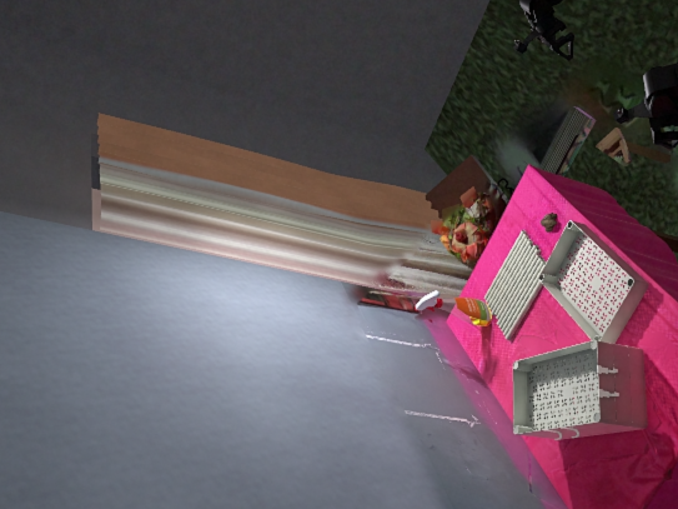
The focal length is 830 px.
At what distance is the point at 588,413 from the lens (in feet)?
7.150

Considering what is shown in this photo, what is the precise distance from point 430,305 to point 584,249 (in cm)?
56.7

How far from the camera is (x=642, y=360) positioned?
2.179 meters

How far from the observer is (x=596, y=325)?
7.785 ft

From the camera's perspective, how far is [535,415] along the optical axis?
2376 millimetres

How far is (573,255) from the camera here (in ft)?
8.277

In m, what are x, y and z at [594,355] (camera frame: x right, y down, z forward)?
(0.678, 0.267, 2.201)

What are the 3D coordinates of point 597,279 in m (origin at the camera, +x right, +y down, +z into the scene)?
(0.748, 0.072, 2.406)

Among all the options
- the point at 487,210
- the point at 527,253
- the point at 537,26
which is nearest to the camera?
the point at 537,26

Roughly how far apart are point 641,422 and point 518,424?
1.220 ft

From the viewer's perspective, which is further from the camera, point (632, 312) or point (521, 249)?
point (521, 249)

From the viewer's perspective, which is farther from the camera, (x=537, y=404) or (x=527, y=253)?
(x=527, y=253)

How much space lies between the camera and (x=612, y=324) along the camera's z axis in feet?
7.395

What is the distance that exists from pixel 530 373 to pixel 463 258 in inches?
33.01

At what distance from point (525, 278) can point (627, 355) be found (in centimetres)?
58.7

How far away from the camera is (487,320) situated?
2.830 metres

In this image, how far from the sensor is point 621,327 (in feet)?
7.438
